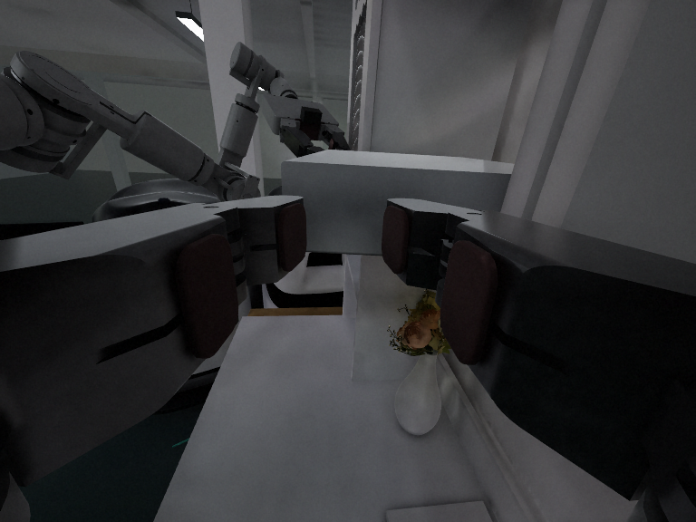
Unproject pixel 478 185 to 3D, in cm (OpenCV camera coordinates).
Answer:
(8.4, -4.8, 16.9)

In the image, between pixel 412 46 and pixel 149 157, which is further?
pixel 149 157

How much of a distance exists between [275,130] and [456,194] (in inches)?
20.50

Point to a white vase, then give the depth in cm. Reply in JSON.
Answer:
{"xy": [426, 412], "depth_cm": 55.7}

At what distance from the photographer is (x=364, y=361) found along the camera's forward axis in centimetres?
69.8

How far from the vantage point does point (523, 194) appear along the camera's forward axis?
0.13m

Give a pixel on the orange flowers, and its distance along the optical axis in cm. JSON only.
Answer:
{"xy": [426, 315], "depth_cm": 52.1}

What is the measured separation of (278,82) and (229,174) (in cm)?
27.2

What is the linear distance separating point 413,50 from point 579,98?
438mm

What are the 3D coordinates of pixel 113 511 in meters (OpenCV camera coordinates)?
(-0.903, 0.966, 1.018)

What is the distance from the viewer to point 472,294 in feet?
0.20

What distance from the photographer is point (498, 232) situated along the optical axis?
6.6 cm

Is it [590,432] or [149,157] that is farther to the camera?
[149,157]

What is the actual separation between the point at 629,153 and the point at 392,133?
0.43m

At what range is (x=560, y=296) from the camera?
4.5cm

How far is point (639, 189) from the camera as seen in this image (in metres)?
0.10

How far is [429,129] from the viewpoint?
1.585 feet

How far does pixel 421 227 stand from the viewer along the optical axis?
0.11m

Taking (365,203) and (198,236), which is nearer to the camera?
(198,236)
